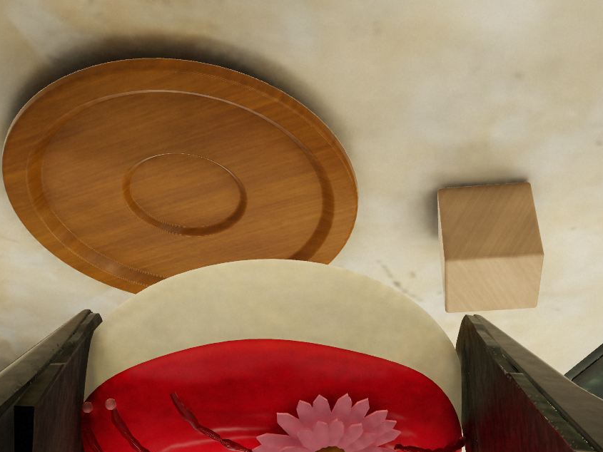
Input: What is the distance between the camera and the small brown wooden block near (483,242)?
[A] 26.0 cm
[B] 40.3 cm
Output: [A]
Input: What is the distance between the camera and the surface at (74,260)?
[A] 126.7 cm
[B] 60.5 cm
[C] 13.8 cm
[D] 28.9 cm
Output: [D]
Input: What is the distance between the camera and the brown wooden saucer near (129,163)?
[A] 99.2 cm
[B] 25.7 cm
[C] 195.0 cm
[D] 50.5 cm
Output: [B]
Input: What is the distance between the camera and the surface at (92,424)?
[A] 20.1 cm
[B] 13.3 cm
Output: [B]
Input: What is the distance between the camera and the surface at (193,346)?
[A] 12.4 cm
[B] 8.2 cm
Output: [A]
Input: What is the distance between the camera and the surface at (57,385)?
[A] 11.9 cm
[B] 23.6 cm
Output: [A]
Input: how far is the brown wooden saucer near (129,163) from the small brown wooden block near (483,242) in real life
[A] 10.9 cm
[B] 22.5 cm
Output: [A]
